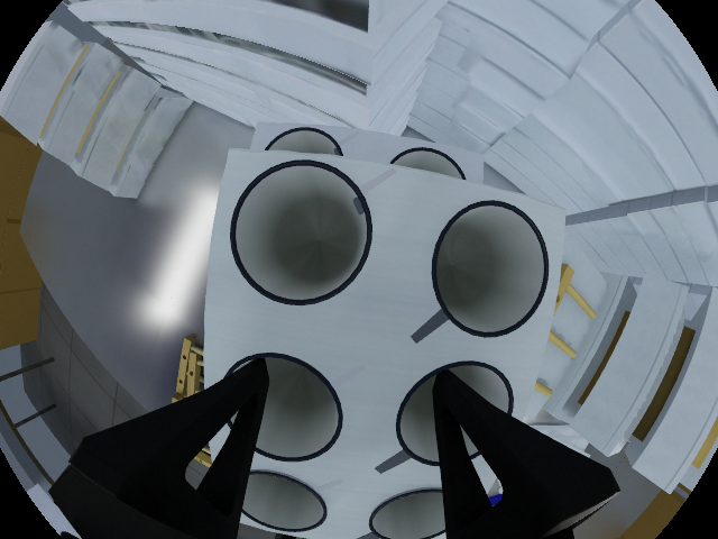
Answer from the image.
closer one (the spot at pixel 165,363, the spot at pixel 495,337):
the spot at pixel 495,337
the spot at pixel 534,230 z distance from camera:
9 centimeters
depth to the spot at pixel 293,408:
14 centimeters
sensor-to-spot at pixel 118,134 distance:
27 centimeters
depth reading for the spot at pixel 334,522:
10 centimeters
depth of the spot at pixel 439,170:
17 centimeters
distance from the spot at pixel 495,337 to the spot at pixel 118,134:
52 centimeters
